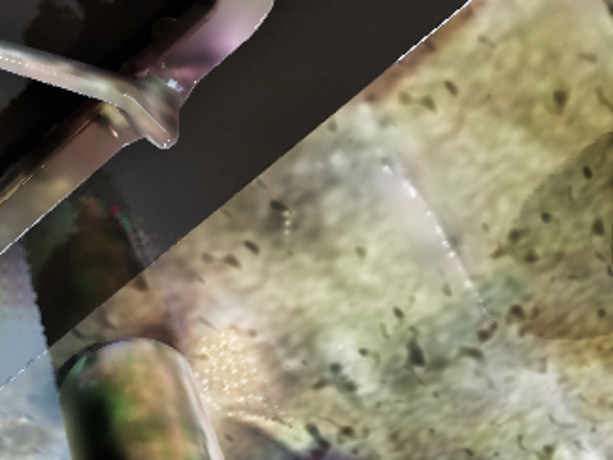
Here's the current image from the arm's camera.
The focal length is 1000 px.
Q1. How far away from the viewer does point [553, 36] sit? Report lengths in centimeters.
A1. Around 38.9 cm

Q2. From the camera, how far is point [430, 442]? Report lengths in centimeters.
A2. Around 50.6 cm

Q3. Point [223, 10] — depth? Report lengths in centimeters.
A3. Around 30.2 cm

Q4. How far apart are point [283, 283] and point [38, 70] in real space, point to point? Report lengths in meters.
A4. Around 0.176 m

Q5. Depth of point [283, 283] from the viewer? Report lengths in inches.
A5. Around 16.3 in

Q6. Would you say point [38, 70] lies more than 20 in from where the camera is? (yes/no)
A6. No

